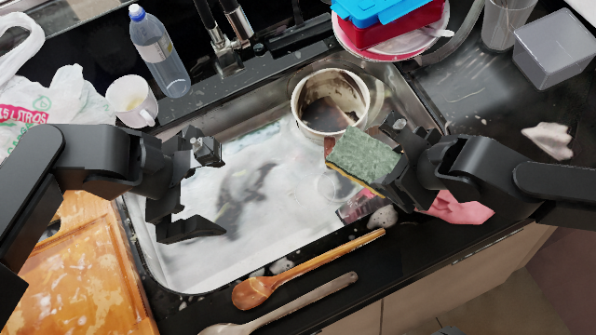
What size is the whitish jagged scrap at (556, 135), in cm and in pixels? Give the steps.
Physical span ≈ 7.8 cm
Opposite edges: (539, 123), (578, 152)
Span in pixels = sqrt((578 - 539)^2 + (152 - 123)^2) = 49 px
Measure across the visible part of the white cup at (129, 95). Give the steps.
Physical span ≈ 9.9 cm
Opposite edges: (120, 77), (144, 126)
Span in pixels = sqrt((144 - 120)^2 + (126 - 77)^2) = 55 px
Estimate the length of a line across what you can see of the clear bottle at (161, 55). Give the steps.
Physical span ≈ 5.8 cm
Opposite edges: (146, 63), (175, 49)
Span in pixels = sqrt((175 - 146)^2 + (63 - 49)^2) = 32 px
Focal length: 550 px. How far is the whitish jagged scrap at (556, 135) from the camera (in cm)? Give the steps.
Distance = focal length * physical span / span in pixels = 550 * 7.8 / 49 = 87.6 cm
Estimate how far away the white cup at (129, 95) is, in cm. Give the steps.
Distance = focal length * physical span / span in pixels = 550 * 9.9 / 55 = 99.0 cm
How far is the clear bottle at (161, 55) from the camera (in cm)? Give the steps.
Distance = focal length * physical span / span in pixels = 550 * 5.8 / 32 = 99.7 cm
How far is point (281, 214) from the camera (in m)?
1.058
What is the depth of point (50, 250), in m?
0.932
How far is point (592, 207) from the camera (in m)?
0.639
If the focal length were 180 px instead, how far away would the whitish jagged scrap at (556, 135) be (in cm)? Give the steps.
Distance = focal length * physical span / span in pixels = 180 * 7.8 / 49 = 28.7 cm
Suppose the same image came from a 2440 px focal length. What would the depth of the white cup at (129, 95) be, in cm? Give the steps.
Distance = focal length * physical span / span in pixels = 2440 * 9.9 / 55 = 439.2 cm
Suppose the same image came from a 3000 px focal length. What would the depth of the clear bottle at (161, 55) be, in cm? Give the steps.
Distance = focal length * physical span / span in pixels = 3000 * 5.8 / 32 = 543.8 cm
